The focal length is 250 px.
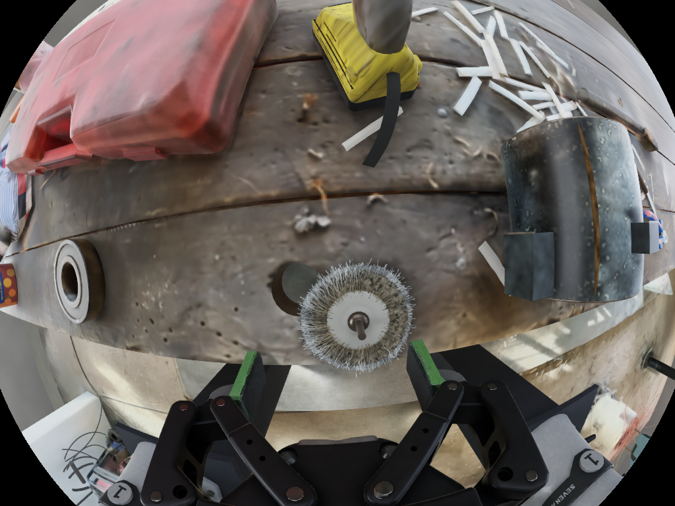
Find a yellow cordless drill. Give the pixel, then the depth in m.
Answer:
(351, 42), 0.146 m

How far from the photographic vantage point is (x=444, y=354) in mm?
616

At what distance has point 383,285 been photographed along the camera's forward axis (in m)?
0.203

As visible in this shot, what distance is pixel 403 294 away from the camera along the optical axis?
210 mm

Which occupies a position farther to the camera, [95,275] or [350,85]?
[95,275]

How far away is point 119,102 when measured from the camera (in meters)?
0.118

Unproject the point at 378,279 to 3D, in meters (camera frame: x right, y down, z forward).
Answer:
(0.034, 0.021, 0.203)

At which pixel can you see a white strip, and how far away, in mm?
(361,136), 206 mm

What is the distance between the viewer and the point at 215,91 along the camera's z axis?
0.484 ft

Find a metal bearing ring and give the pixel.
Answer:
[80,271]

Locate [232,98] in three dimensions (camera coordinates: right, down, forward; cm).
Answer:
(-9.1, -13.4, 17.6)

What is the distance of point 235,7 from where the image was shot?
12.7 centimetres

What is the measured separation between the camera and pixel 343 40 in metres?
0.151

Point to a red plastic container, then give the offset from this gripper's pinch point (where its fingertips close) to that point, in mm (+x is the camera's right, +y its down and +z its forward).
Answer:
[111, 82], offset (-195, -211, -33)

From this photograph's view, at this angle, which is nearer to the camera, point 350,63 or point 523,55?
point 350,63

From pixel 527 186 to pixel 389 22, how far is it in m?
0.148

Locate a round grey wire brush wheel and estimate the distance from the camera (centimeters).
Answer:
[352, 310], 20.3 centimeters

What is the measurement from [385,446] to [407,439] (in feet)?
0.038

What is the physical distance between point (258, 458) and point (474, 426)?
0.315 feet

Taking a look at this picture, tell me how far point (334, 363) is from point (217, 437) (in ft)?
0.425

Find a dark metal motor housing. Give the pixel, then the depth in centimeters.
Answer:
(594, 199), 9.5 centimeters

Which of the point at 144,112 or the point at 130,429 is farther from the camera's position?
the point at 130,429

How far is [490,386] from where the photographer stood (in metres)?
0.085
